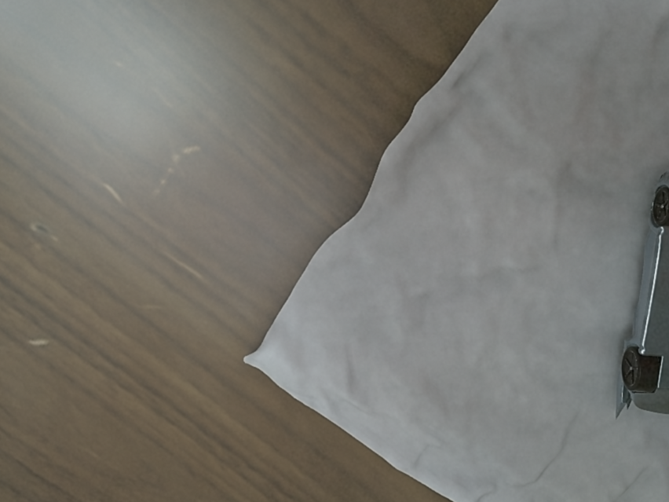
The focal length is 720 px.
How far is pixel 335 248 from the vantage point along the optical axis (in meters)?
0.206

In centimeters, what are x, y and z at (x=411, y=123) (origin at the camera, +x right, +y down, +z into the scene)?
(2.1, -3.4, 19.4)

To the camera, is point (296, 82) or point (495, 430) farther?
point (495, 430)

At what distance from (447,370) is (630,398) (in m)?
0.052

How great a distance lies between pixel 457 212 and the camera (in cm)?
20.4

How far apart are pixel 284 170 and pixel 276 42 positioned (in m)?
0.035

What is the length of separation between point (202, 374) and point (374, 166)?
8.3 cm

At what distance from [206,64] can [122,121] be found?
0.029 meters

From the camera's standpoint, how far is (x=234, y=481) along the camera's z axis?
0.233 meters

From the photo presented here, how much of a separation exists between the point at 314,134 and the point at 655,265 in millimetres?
98

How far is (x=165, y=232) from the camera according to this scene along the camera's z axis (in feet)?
0.691

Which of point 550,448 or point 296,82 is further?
point 550,448

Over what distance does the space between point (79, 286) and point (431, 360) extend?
10.7cm

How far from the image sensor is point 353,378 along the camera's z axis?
21.6cm

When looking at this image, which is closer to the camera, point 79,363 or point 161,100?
point 161,100

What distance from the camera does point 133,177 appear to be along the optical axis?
0.206 m

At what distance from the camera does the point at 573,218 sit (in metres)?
0.203

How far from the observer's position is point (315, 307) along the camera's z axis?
0.210 m

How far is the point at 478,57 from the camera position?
0.624 feet

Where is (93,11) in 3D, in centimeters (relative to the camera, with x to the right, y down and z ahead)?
(-6.5, -6.5, 19.4)

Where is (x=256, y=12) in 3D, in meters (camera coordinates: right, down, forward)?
(-0.021, -0.064, 0.193)
